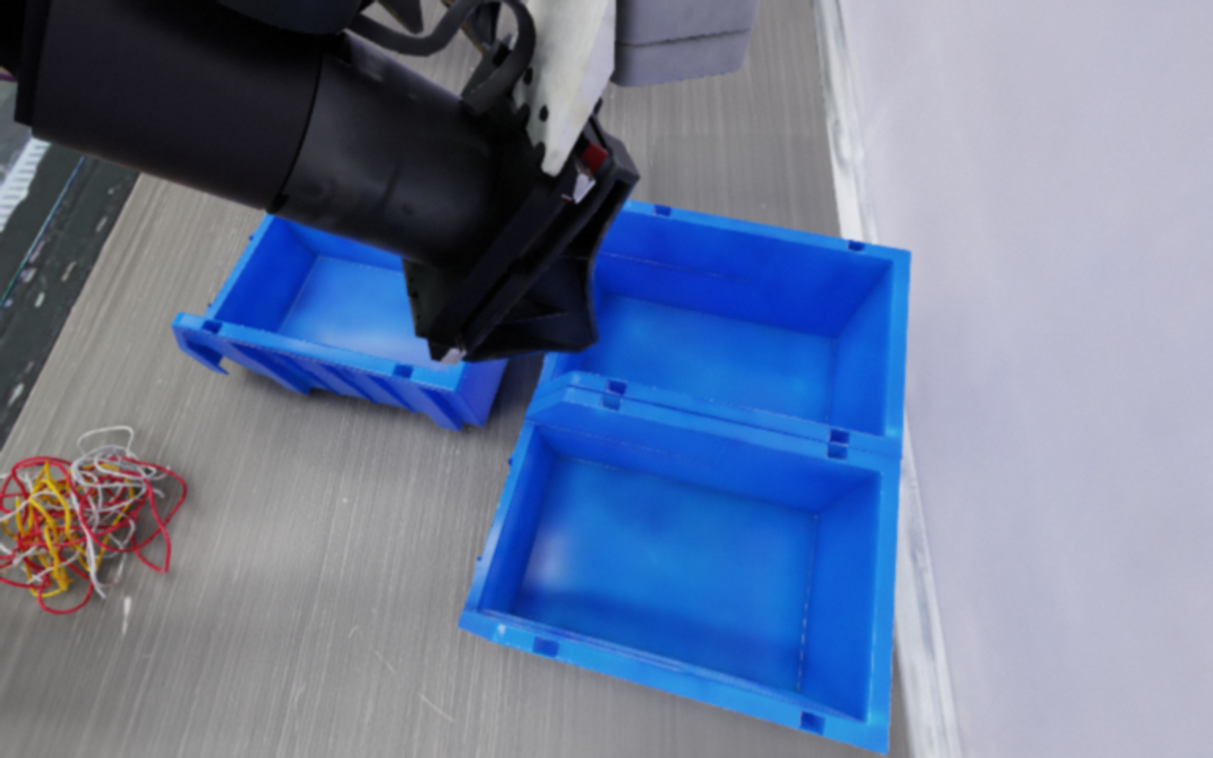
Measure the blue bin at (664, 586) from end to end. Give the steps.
Actual span: about 24.1 cm
Edges: (500, 494), (893, 607)
Apparent span = sqrt((893 - 500)^2 + (607 - 494)^2) = 409 px
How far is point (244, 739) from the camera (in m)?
0.383
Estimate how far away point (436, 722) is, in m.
0.385
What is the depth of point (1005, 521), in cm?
36.1
